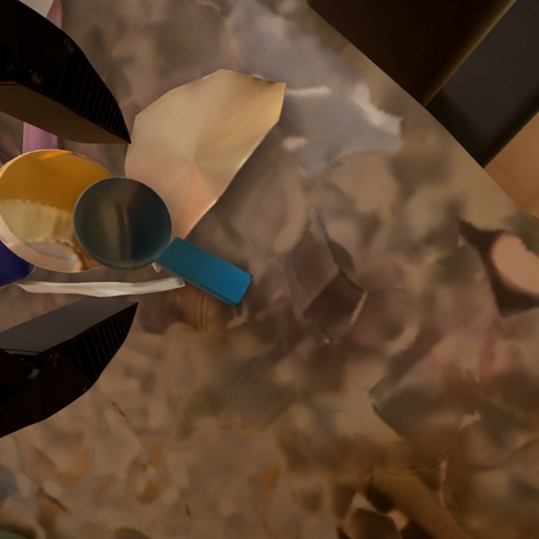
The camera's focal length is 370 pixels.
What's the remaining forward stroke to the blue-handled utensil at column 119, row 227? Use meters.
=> 0.013m
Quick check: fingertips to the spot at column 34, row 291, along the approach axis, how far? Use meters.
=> 0.024m
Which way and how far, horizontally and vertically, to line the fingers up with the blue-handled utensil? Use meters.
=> 0.008m left; 0.002m down
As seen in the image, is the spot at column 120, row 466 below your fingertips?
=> yes
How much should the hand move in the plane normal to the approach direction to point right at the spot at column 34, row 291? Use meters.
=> 0.070m left; 0.040m down
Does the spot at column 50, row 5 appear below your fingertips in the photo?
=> no
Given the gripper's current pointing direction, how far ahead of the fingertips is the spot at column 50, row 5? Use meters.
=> 0.019m
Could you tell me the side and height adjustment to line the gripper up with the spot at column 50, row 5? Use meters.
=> 0.043m left; 0.113m up
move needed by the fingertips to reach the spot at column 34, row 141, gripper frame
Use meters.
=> 0.056m left; 0.044m up; 0.016m forward
